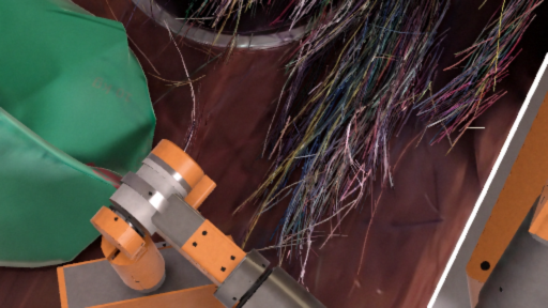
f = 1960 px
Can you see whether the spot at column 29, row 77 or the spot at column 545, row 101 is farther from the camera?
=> the spot at column 545, row 101
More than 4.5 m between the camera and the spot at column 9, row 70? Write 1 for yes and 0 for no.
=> 0
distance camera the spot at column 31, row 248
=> around 1.9 m
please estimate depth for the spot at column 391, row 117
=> around 1.9 m
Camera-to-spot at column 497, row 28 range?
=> around 2.0 m
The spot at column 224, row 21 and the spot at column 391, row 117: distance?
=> around 0.2 m
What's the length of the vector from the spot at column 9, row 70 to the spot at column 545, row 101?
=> around 0.8 m
